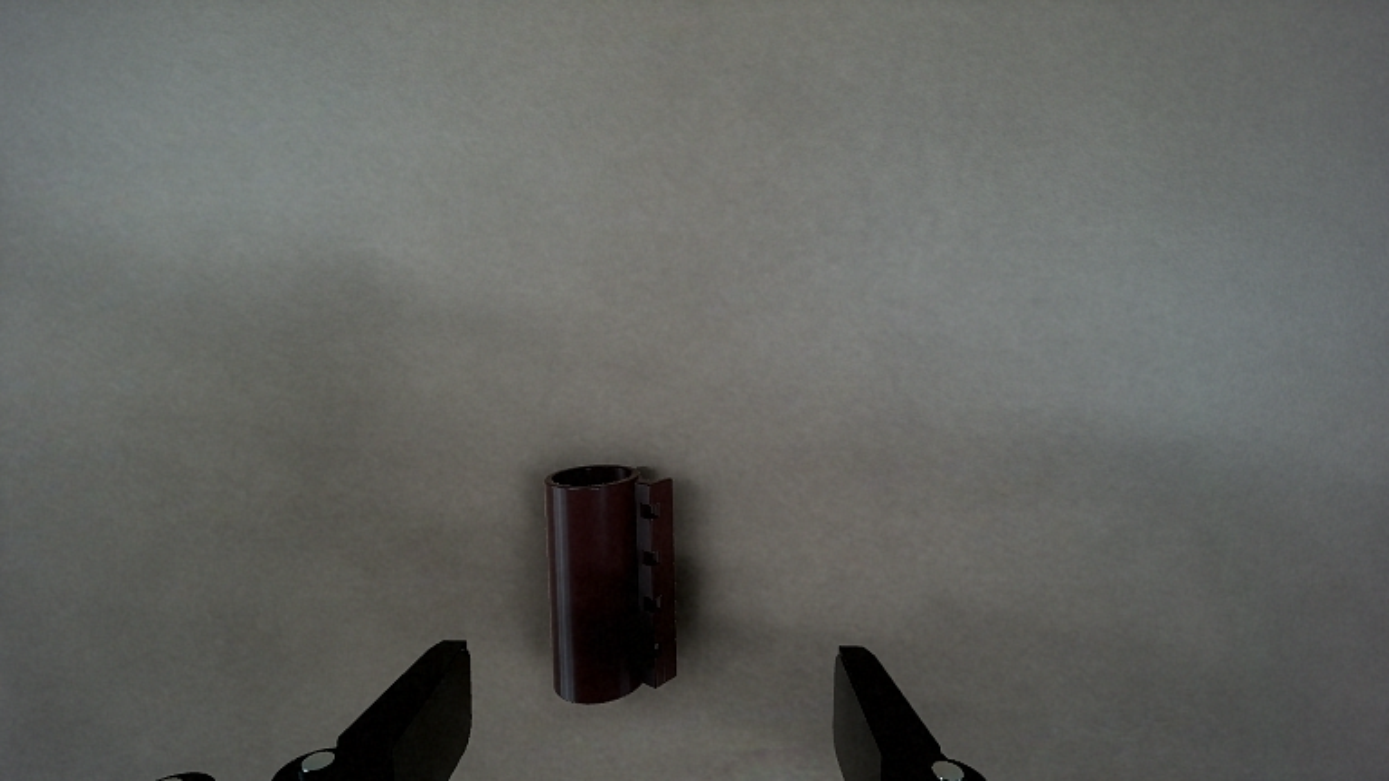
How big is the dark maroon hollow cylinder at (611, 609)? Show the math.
Physical size ~ 6.5 cm
Edge pixels: (607, 464), (615, 699)
Apparent size = sqrt((615 - 607)**2 + (699 - 464)**2) = 235 px
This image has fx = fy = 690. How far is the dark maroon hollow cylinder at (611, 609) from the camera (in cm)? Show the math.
Depth = focal length * physical size / apparent size = 690 * 6.5 / 235 = 19.1 cm
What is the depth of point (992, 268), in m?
0.199
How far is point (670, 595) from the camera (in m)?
0.196
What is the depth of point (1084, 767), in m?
0.217
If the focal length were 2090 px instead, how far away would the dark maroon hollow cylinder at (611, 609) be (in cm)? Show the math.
Depth = focal length * physical size / apparent size = 2090 * 6.5 / 235 = 57.8 cm
